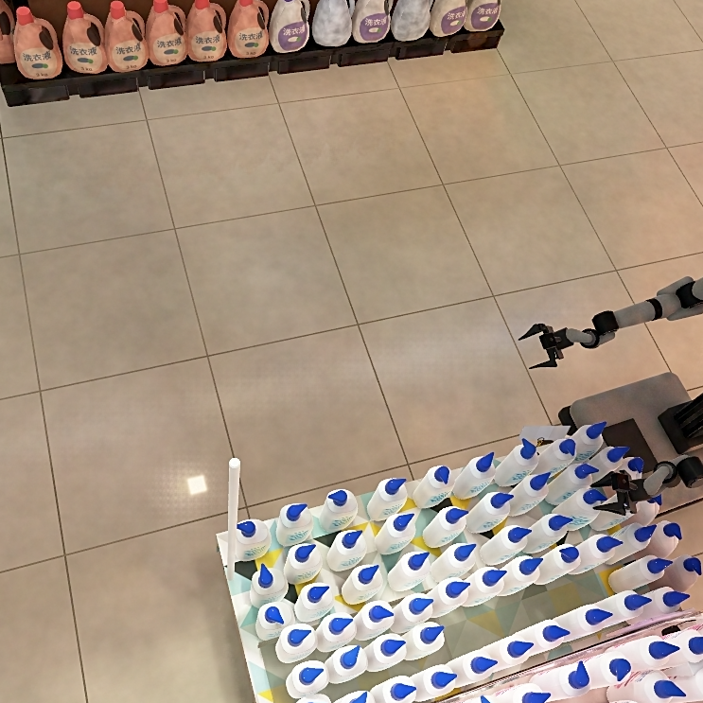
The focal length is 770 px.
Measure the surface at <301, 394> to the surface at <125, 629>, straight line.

100 centimetres

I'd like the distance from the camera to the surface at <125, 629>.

244 centimetres

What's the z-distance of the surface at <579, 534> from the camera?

223 centimetres

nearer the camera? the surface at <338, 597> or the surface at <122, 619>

the surface at <338, 597>

